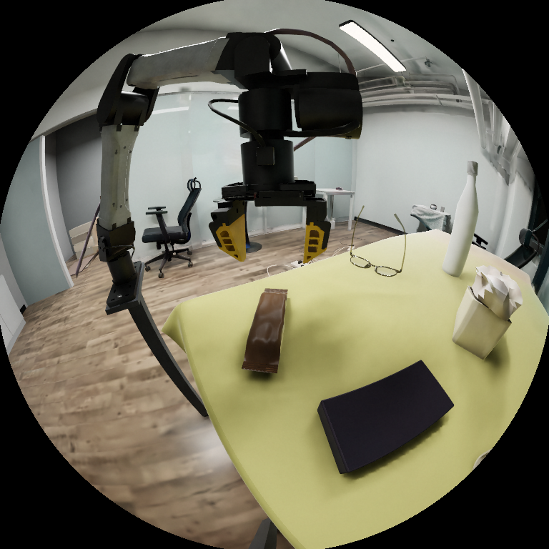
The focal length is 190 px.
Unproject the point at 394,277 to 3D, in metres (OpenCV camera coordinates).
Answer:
(0.283, 0.008, 0.394)

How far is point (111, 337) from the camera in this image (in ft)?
3.600

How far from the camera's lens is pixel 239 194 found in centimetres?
18.5

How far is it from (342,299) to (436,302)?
0.221 metres

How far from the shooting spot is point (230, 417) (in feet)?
0.514

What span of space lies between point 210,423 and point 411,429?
931 millimetres

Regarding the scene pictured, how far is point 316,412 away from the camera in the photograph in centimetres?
16.0

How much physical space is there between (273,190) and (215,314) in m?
0.219

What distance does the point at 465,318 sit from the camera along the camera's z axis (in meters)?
0.185

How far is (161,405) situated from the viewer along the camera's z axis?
0.733 metres

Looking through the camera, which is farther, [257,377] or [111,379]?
[111,379]

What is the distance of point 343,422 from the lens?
12.7cm

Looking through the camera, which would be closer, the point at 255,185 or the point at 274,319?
the point at 255,185

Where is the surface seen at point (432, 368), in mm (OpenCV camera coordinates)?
(217, 129, 179)

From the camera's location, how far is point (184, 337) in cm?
26.2

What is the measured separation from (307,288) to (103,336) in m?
1.725
